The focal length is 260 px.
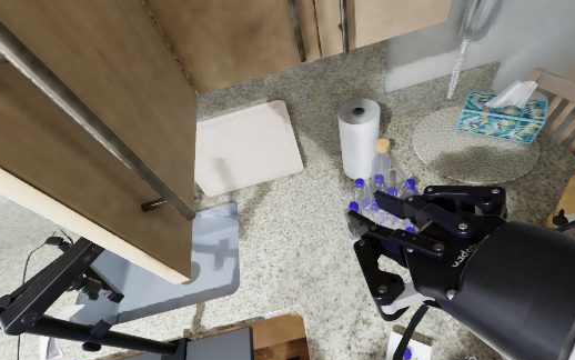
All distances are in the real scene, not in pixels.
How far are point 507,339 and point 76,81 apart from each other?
348 mm

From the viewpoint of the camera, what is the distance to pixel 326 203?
3.332ft

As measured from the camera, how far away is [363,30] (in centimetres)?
51.2

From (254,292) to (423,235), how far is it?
78.8 centimetres

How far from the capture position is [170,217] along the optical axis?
0.303m

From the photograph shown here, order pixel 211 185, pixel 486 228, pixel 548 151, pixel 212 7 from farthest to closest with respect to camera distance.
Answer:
pixel 211 185 → pixel 548 151 → pixel 212 7 → pixel 486 228

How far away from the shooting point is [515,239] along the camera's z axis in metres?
0.128

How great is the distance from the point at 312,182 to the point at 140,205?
0.879 m

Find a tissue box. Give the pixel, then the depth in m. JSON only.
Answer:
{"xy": [493, 125], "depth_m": 0.840}

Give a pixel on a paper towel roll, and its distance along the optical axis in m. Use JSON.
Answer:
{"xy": [359, 137], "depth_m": 0.865}

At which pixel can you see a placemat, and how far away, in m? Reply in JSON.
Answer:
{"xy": [439, 145], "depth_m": 0.909}

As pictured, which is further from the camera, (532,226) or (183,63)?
(183,63)

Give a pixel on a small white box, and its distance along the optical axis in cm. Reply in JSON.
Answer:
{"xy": [422, 352], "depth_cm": 61.6}

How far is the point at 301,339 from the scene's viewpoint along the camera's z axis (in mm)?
1484

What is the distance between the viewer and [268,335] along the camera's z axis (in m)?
1.195

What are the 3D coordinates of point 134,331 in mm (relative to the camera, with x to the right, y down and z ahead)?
(-514, 516, 891)

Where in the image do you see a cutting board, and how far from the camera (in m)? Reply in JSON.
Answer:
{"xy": [265, 135], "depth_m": 1.013}

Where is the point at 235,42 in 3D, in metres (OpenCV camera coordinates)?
(-0.095, -0.259, 0.501)

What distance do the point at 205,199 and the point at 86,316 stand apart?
63.1 centimetres

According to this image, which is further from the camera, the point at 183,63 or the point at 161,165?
the point at 183,63

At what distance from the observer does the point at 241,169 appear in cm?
111.0

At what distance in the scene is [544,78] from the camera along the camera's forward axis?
88.7 centimetres
